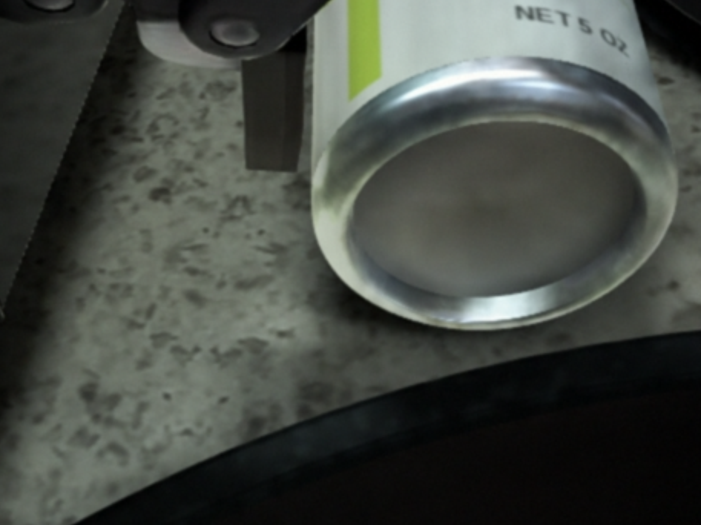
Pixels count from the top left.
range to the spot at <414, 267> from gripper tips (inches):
1.1
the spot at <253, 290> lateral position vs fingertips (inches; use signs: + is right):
-1.6
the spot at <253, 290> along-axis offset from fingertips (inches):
1.5
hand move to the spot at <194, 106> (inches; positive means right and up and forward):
[-2.1, 1.3, 2.3]
